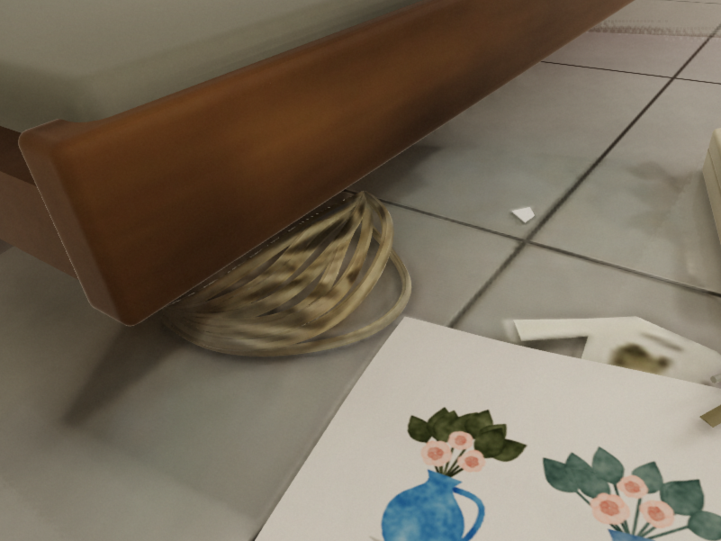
<question>How far does the camera sit from the coiled beige cord near (232, 312)?</question>
<answer>36.4 cm</answer>
<question>How far is the spot at (350, 460) from me, looking through this camera?</question>
<answer>27.9 cm</answer>
<question>Is it the spot at (429, 358) or the spot at (555, 485) that's closer to the camera?</question>
<answer>the spot at (555, 485)</answer>
